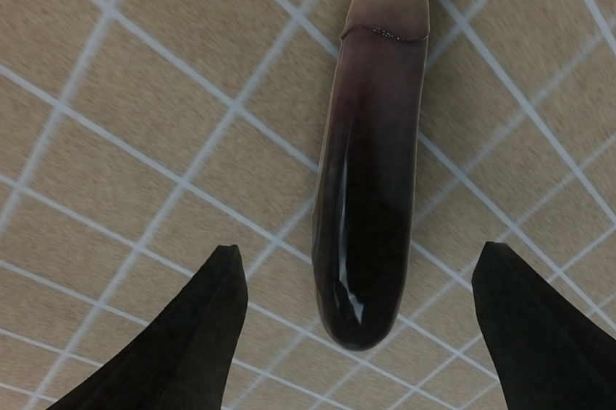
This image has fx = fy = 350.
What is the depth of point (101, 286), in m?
0.16
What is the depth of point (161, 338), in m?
0.07
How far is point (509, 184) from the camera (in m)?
0.17
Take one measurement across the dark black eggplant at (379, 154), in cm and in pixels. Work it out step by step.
True span ≈ 3.3 cm
Endpoints: (321, 150), (416, 158)
Span in pixels = sqrt((416 - 321)^2 + (158 - 150)^2) = 95 px
